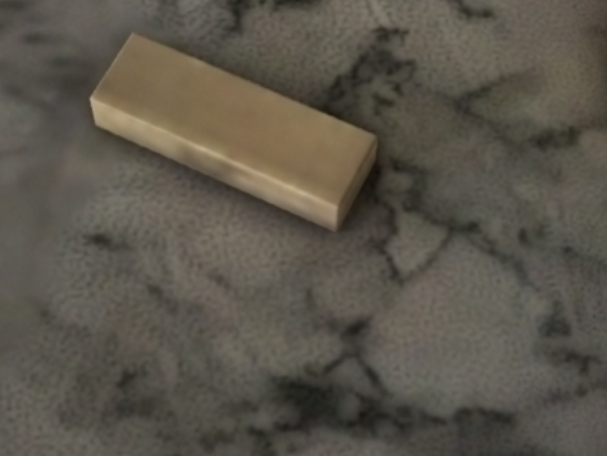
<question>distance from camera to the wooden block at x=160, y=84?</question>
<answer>Roughly 0.401 m</answer>
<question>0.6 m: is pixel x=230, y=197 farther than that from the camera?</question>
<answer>No</answer>
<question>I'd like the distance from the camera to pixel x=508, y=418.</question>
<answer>Roughly 0.377 m</answer>
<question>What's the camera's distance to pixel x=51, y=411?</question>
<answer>Roughly 0.376 m</answer>
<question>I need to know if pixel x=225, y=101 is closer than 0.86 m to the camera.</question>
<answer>Yes</answer>
